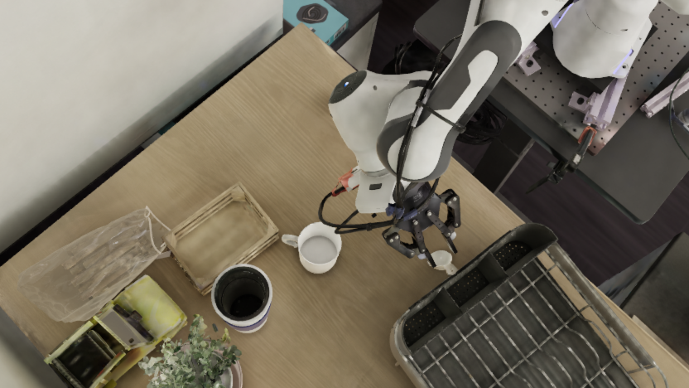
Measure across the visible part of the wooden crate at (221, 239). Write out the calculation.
Real size ≈ 16.2 cm
Edges: (181, 267), (260, 206)
Apparent size = √((260 - 181)² + (267 - 206)²) = 100 px
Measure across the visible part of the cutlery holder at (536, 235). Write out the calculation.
Real size ≈ 6.4 cm
Edges: (459, 269), (483, 299)
Apparent size = √((483 - 459)² + (299 - 269)²) = 38 px
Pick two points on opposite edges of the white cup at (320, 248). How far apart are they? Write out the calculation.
Real size ≈ 8.0 cm
Edges: (304, 228), (333, 265)
Apparent size = √((333 - 304)² + (265 - 228)²) = 47 px
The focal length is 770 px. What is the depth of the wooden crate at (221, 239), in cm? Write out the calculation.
Distance from the camera = focal length × real size / apparent size = 770 × 16.2 / 100 = 124.7 cm
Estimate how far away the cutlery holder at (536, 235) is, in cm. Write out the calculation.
Distance from the camera = focal length × real size / apparent size = 770 × 6.4 / 38 = 129.7 cm
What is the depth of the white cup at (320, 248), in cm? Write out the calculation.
Distance from the camera = focal length × real size / apparent size = 770 × 8.0 / 47 = 131.1 cm
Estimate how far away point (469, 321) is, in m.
1.283
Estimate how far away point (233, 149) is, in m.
1.403
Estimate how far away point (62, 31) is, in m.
1.080
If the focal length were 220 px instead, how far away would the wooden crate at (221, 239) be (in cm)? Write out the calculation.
Distance from the camera = focal length × real size / apparent size = 220 × 16.2 / 100 = 35.6 cm
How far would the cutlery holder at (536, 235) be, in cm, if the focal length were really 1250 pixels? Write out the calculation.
Distance from the camera = focal length × real size / apparent size = 1250 × 6.4 / 38 = 210.5 cm
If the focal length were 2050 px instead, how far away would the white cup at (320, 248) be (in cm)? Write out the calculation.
Distance from the camera = focal length × real size / apparent size = 2050 × 8.0 / 47 = 348.9 cm
